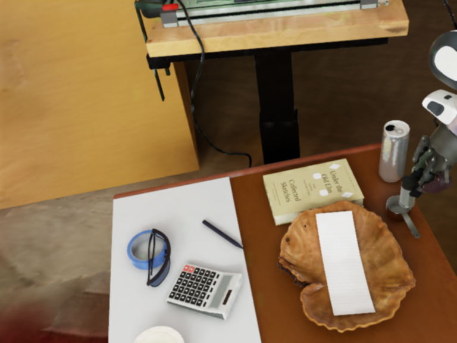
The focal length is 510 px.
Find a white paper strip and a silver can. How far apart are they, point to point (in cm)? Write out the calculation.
White paper strip: at (335, 264), depth ≈ 105.0 cm
Silver can: at (389, 150), depth ≈ 112.7 cm
Gap across the image ≈ 27.5 cm
Depth gap = 112.7 - 105.0 = 7.7 cm
Total distance = sqrt(gap across the image^2 + depth gap^2) = sqrt(27.5^2 + 7.7^2) = 28.6 cm
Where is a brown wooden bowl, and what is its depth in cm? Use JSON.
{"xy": [304, 270], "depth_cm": 104.9}
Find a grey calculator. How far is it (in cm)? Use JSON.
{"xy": [215, 286], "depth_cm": 103.8}
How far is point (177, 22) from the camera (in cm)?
126.9
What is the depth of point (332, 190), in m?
1.165
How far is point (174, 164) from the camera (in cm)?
193.3
